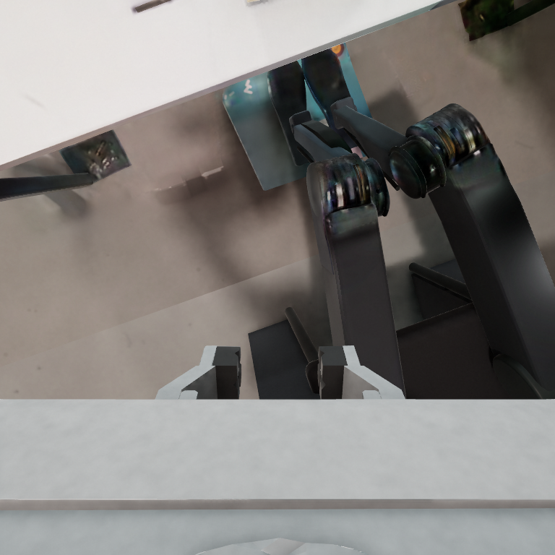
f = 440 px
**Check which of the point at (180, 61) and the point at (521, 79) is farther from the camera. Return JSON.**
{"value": "point at (521, 79)"}

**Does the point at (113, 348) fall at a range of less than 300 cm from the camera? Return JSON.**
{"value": true}

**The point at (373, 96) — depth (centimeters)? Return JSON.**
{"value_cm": 114.9}

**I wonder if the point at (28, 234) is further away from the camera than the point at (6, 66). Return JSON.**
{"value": true}

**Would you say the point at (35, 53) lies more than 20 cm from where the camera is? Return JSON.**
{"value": true}

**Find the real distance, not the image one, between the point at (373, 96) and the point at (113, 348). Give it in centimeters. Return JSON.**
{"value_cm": 97.4}

